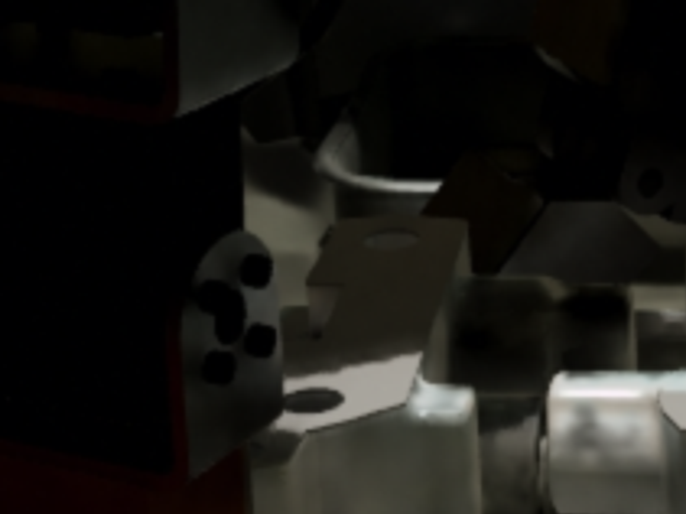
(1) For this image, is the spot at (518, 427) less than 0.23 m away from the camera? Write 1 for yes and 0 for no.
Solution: 0
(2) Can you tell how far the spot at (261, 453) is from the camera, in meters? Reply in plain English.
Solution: About 0.406 m.
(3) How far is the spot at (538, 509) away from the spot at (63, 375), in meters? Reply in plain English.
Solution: The distance is about 0.086 m.
